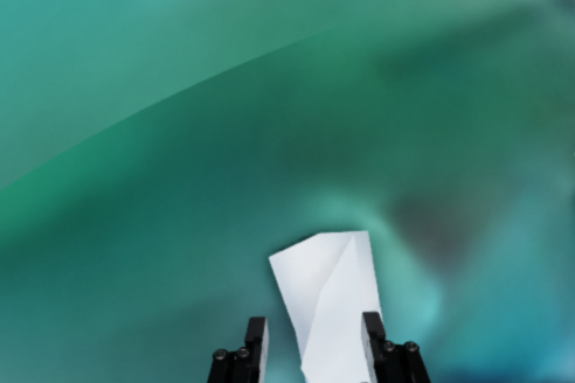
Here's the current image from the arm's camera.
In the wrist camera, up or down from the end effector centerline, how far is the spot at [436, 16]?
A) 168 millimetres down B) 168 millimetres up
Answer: B
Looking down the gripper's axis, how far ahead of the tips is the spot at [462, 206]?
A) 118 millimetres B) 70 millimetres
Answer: B
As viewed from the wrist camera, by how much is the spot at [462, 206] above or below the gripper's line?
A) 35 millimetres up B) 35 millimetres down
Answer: A
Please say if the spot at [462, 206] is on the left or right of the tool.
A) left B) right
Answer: B
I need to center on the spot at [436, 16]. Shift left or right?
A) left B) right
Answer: B
